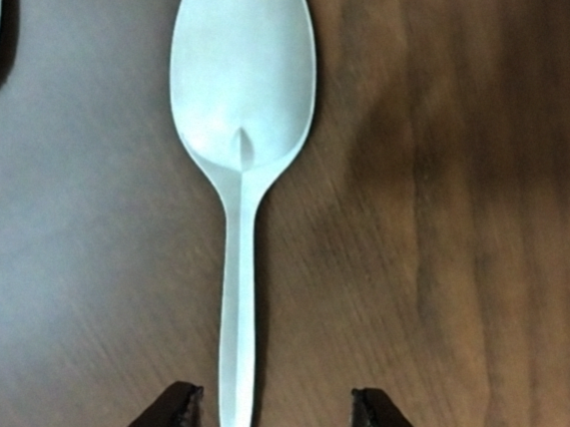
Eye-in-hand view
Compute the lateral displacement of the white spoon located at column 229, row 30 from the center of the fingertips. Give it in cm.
1 cm to the left.
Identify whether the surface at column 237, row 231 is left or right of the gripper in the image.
Left.
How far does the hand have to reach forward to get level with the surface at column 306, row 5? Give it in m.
0.06 m.
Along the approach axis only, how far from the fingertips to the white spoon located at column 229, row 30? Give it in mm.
46 mm.
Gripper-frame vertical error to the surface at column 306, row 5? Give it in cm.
7 cm up.
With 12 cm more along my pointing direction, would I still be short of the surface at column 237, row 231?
Nope.
